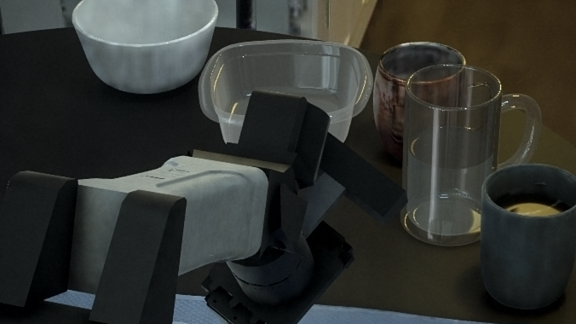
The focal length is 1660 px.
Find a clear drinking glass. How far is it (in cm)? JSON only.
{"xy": [436, 142], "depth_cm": 150.2}
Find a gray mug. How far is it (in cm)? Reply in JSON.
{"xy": [521, 272], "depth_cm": 144.1}
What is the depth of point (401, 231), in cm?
158.8
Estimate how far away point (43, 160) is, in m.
1.715
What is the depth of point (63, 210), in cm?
85.0
